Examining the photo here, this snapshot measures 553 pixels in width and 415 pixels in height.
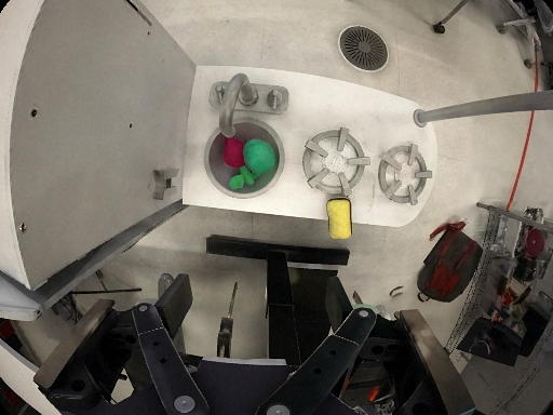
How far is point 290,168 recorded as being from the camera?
0.465 meters

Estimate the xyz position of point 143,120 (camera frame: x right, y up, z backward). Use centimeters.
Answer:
(-18.0, 11.8, -26.4)

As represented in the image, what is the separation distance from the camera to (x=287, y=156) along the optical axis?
0.460 metres

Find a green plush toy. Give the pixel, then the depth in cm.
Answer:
(255, 149), 43.2 cm

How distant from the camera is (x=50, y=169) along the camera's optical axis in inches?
4.81

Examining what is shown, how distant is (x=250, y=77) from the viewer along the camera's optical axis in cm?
42.1

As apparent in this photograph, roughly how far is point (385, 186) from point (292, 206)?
208 mm

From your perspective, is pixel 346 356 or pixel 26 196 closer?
pixel 346 356

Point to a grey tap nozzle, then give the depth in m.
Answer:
(232, 96), 0.279 m

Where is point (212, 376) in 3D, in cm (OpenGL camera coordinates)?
(-2.1, -5.6, -6.1)

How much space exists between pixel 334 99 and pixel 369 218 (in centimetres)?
27.0

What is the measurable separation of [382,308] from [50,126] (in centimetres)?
129.7

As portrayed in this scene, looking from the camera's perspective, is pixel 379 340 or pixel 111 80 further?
pixel 111 80

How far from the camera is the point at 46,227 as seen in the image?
0.404 ft

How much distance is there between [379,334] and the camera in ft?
0.265

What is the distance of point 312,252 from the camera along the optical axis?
0.950 metres

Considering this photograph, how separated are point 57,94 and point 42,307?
0.579ft

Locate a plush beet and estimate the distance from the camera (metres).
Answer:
[233,150], 0.459 metres

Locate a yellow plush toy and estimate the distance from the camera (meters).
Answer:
(335, 210), 0.440 meters

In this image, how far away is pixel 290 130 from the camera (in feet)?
1.471
